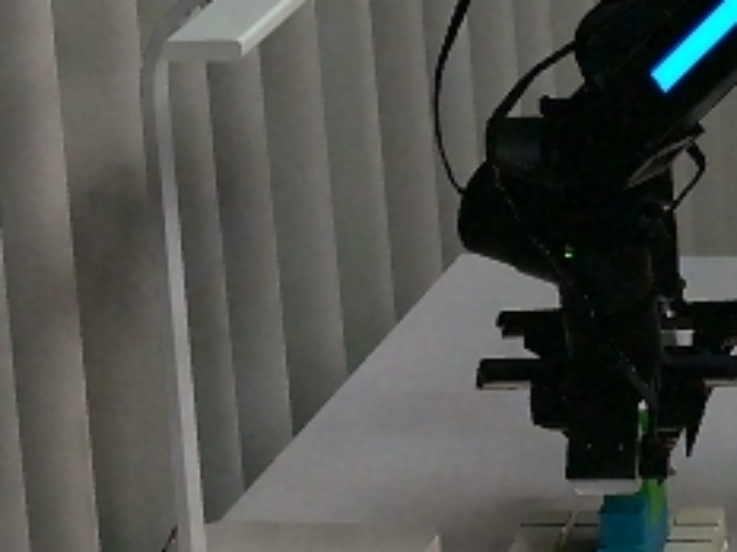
Q1. distance camera the spot at 729,429
I need it in feet. Roughly is fine.
A1. 14 ft

Q2. If I drew a straight line from the spot at 360,382 to the spot at 595,87, how long would it be in feet? Roughly is fine.
A2. 2 ft

Q3. hey which is further back, the spot at 360,382 or the spot at 595,87
A3. the spot at 360,382

Q4. How far from the camera would you say the blue block @ 636,547 is in feet? Roughly is fine.
A4. 13 ft

